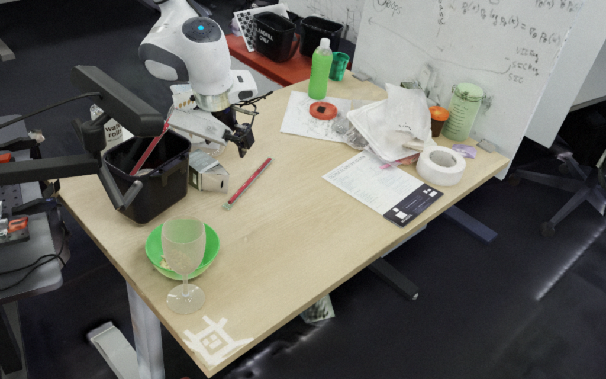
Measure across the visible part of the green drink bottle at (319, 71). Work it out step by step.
Physical size ≈ 18.2 cm
Edges: (315, 99), (324, 48)
Size in the image = √((324 - 315)² + (99 - 48)²) = 52 px
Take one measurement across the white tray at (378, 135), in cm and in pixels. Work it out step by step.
Physical size ≈ 20.4 cm
Edges: (364, 105), (403, 158)
Size in the image = √((403 - 364)² + (158 - 105)²) = 66 px
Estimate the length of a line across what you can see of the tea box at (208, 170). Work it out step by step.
Physical size ≈ 9.2 cm
Edges: (207, 189), (210, 155)
Size in the image = √((210 - 207)² + (189 - 155)²) = 34 px
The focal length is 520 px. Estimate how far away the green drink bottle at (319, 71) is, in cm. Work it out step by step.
Distance from the camera = focal length × physical size / size in the image = 520 × 18.2 / 52 = 182.0 cm
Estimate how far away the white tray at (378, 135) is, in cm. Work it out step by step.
Distance from the camera = focal length × physical size / size in the image = 520 × 20.4 / 66 = 160.7 cm
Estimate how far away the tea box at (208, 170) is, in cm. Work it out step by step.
Distance from the camera = focal length × physical size / size in the image = 520 × 9.2 / 34 = 140.7 cm
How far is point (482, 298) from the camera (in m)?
2.188
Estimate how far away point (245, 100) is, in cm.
112.3
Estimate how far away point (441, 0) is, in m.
1.653
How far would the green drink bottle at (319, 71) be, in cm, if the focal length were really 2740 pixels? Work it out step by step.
Distance from the camera = focal length × physical size / size in the image = 2740 × 18.2 / 52 = 959.0 cm
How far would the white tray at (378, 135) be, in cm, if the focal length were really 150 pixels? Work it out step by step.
Distance from the camera = focal length × physical size / size in the image = 150 × 20.4 / 66 = 46.4 cm
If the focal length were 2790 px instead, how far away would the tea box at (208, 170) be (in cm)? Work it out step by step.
Distance from the camera = focal length × physical size / size in the image = 2790 × 9.2 / 34 = 754.9 cm
